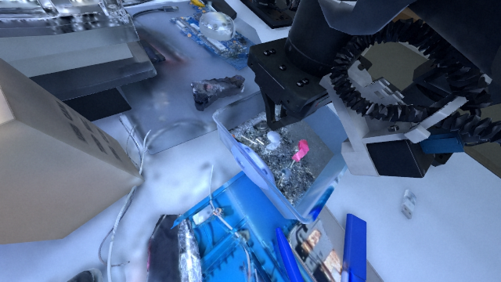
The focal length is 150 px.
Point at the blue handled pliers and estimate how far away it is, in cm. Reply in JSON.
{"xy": [354, 262], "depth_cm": 16.4}
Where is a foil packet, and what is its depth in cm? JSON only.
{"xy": [171, 244], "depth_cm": 15.5}
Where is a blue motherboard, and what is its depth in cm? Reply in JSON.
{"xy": [235, 55], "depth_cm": 33.4}
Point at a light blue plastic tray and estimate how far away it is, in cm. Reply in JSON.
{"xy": [322, 119], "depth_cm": 23.6}
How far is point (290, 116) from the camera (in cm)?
14.5
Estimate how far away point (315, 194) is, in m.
0.178
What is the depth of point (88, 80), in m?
0.179
